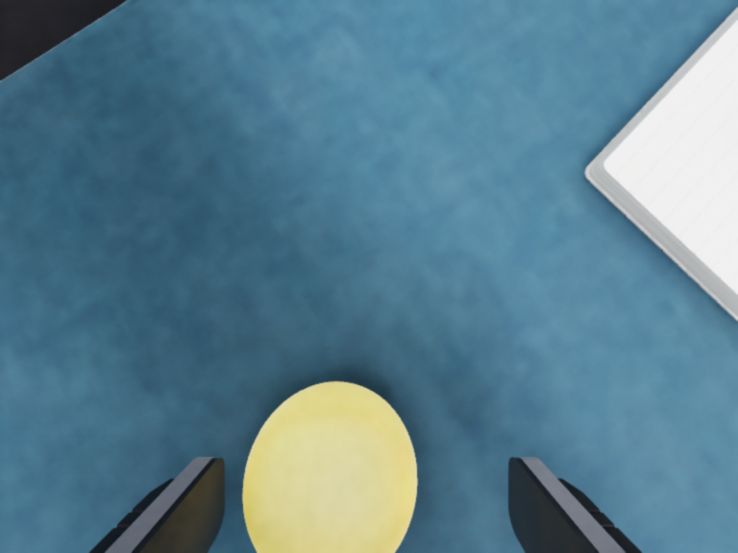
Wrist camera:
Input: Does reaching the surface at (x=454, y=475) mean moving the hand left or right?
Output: From what I can see, right.
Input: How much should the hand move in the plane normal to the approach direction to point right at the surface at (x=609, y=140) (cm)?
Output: Shift 9.9 cm to the right and 11.8 cm up.
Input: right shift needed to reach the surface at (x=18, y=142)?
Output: no
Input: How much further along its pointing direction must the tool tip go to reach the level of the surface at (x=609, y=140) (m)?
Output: 0.026 m or so.
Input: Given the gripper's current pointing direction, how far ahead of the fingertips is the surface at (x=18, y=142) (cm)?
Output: 2.6 cm or so.
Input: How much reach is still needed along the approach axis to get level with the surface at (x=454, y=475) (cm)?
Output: Roughly 2.0 cm ahead of the tips.
